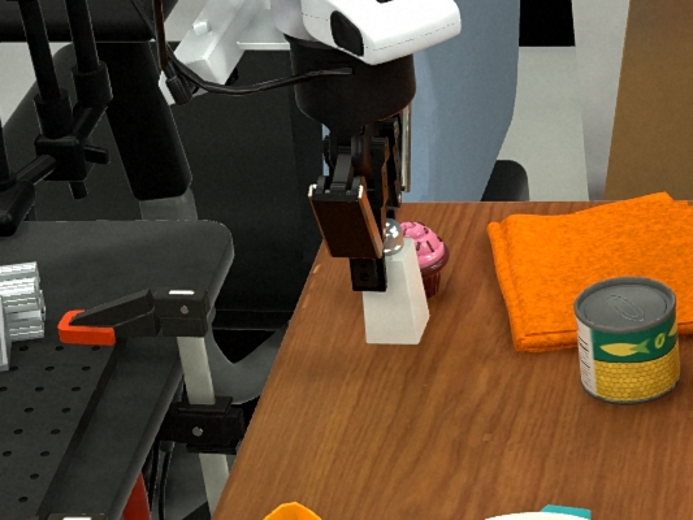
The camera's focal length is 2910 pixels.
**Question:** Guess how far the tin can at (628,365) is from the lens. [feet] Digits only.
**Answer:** 5.9

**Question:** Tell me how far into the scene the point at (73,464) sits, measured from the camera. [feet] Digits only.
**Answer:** 6.1

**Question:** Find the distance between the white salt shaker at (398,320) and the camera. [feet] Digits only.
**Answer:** 6.1

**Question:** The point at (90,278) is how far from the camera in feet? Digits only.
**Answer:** 6.8

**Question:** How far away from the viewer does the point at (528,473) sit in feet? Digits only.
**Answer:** 5.8

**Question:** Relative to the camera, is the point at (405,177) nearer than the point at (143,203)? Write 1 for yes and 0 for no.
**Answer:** 1

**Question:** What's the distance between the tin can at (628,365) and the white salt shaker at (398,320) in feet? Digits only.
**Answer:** 0.5

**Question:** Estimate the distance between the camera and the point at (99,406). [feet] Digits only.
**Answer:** 6.3

